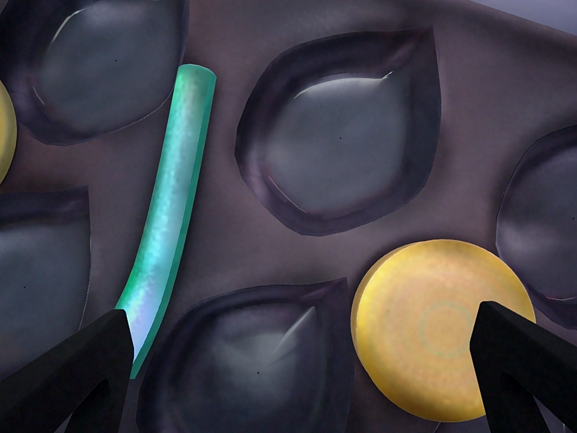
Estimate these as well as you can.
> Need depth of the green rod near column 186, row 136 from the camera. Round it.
It's roughly 15 cm from the lens.
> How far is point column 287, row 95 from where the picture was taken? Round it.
19 cm, roughly.
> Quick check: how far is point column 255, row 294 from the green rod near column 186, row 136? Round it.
Looks like 6 cm.
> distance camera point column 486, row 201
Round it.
About 17 cm.
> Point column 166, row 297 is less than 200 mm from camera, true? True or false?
True.
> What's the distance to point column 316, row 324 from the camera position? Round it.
It's roughly 18 cm from the lens.
